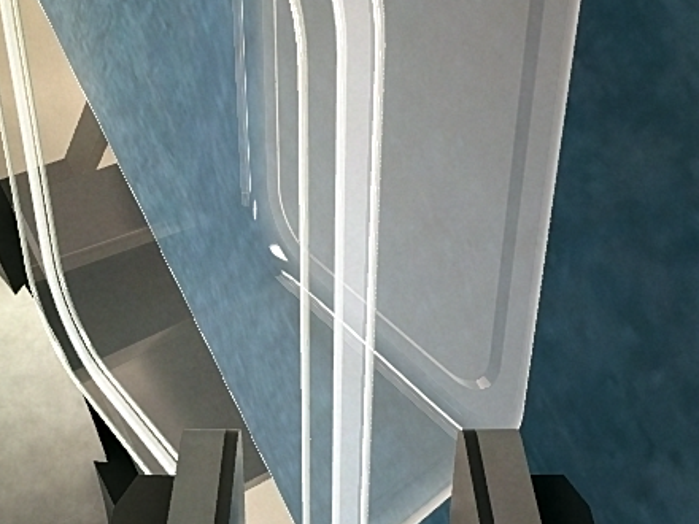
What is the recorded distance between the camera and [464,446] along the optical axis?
137mm

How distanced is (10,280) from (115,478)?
0.288 ft

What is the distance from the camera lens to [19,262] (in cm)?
46.2

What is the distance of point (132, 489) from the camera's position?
5.31 inches

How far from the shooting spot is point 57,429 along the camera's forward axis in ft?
1.448

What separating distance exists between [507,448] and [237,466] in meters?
0.031

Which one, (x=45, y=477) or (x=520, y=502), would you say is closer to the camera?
(x=520, y=502)

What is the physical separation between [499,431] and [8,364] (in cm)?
33.7

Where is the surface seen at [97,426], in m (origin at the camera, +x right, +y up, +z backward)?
(-0.097, -0.063, -0.452)

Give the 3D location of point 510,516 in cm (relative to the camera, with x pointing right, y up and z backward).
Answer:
(1.7, -2.7, -12.8)

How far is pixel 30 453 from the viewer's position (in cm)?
43.9

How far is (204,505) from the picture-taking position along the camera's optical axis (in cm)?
12.8

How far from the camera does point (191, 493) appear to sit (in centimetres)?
12.9

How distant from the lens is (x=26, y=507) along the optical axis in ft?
1.451

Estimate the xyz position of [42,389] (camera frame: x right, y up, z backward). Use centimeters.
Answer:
(-11.6, -4.8, -44.1)

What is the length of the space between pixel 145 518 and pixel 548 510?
4.5 cm

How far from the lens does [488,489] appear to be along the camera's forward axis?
131mm

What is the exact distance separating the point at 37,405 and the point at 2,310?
0.137 ft

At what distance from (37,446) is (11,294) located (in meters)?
0.061
